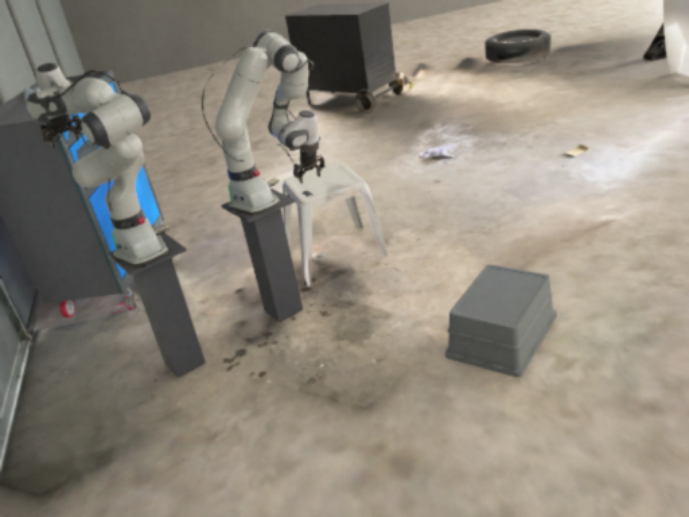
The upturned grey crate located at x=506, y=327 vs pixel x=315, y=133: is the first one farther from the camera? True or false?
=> false
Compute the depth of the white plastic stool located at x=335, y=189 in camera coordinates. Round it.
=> About 3.1 m.
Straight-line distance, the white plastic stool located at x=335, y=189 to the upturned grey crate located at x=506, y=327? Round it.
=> Roughly 1.1 m.
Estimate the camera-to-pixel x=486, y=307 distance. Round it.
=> I'd say 2.4 m.
